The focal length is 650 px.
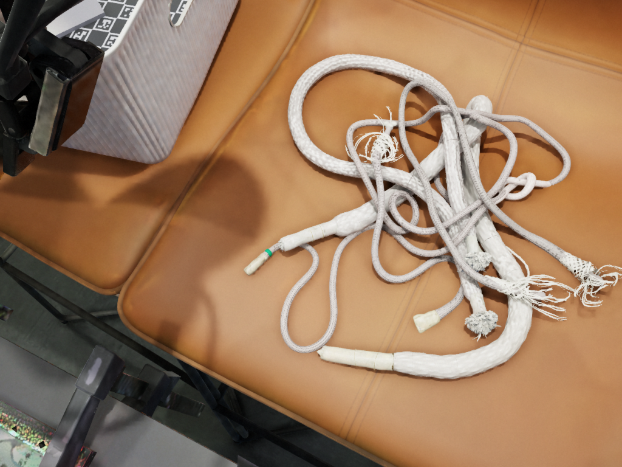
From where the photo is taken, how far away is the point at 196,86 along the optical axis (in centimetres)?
62.7

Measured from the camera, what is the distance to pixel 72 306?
1.05 m

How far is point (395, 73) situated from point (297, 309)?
0.25m

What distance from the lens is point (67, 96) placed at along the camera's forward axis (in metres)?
0.31

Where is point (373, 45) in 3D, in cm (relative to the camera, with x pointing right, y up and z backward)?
(6.3, 18.9, -65.6)

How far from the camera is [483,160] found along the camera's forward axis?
62.0cm

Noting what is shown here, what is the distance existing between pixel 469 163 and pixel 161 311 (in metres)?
0.29

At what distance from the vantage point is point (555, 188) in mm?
595

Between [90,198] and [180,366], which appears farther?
[180,366]

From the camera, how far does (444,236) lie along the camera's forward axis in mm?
559

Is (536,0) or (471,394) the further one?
(536,0)

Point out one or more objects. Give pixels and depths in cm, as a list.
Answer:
- thin white rope [561, 256]: 55.6 cm
- thick white rope [354, 357]: 53.8 cm
- long thin white cord [481, 118]: 57.6 cm

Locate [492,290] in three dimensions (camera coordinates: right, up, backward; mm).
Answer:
(157, -49, -562)

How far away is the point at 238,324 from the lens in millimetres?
561

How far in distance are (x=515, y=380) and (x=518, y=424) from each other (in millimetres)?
34

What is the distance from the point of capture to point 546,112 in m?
0.62

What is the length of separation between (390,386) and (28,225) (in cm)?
37.7

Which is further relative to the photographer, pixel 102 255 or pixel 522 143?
pixel 522 143
